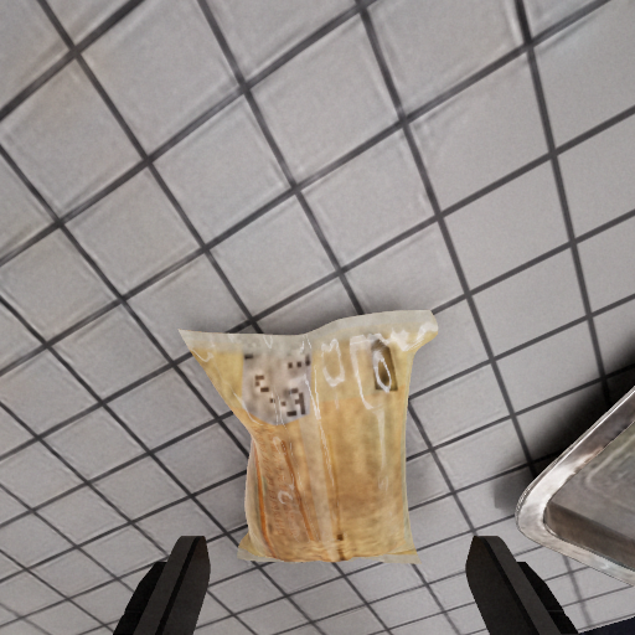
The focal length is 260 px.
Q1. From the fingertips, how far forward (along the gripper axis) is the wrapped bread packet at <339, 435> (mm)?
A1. 21 mm.

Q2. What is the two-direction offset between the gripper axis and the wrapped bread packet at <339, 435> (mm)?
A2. Right: 2 mm / up: 22 mm.

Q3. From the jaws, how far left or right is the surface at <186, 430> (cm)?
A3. Left: 7.9 cm.

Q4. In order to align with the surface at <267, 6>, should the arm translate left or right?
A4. Left.

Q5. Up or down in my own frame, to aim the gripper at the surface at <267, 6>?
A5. Up.

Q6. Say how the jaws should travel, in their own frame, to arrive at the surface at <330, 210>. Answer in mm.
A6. Left: 1 mm / up: 109 mm / forward: 53 mm.

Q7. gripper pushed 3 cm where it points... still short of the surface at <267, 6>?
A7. Yep.

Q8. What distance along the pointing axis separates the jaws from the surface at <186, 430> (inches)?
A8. 2.1 in.

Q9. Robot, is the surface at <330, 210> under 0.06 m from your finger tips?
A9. Nope.

